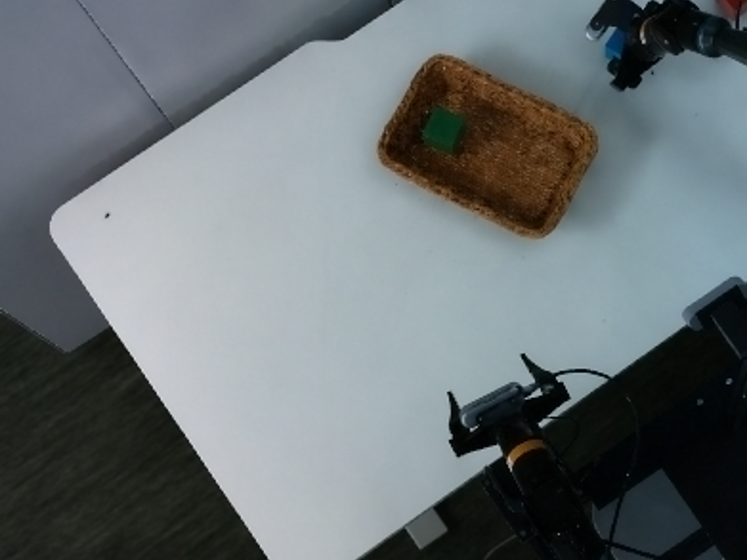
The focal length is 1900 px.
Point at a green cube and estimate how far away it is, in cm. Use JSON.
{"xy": [448, 134], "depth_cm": 282.1}
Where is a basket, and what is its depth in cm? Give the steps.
Pixel: (583, 142)
Edges: (399, 101), (576, 190)
Span in the image = sqrt((576 - 399)^2 + (190 - 101)^2) = 198 px
Actual span ≈ 30.0 cm
Depth = focal length * actual span / span in the image = 1900 * 30.0 / 198 = 287.9 cm
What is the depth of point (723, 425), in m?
2.734
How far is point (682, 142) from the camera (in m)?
2.887
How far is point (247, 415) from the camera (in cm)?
279.5
